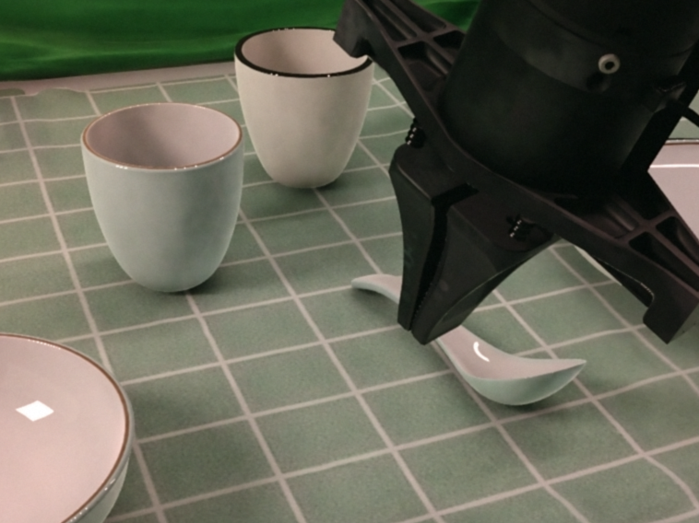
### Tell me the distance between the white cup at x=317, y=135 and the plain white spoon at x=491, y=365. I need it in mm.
about 174 mm

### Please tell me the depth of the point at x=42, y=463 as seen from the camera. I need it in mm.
about 406 mm

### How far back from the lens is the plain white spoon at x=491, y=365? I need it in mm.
about 477 mm

